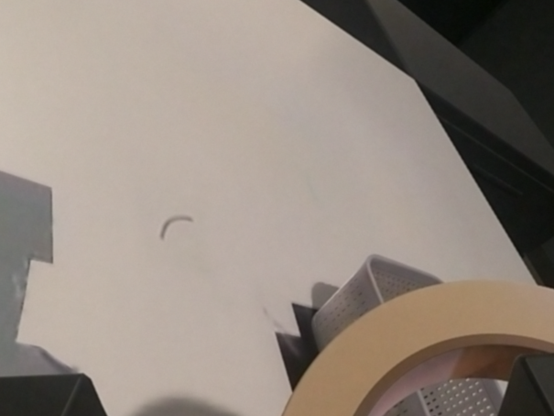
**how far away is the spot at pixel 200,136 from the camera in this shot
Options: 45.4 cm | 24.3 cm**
45.4 cm

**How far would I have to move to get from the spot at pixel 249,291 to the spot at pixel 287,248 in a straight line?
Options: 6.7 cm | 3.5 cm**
6.7 cm

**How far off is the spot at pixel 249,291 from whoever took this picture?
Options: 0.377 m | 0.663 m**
0.377 m

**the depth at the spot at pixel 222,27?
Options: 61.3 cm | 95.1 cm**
61.3 cm

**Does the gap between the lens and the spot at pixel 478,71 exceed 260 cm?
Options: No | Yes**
No

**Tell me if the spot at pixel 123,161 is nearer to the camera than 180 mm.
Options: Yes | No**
No

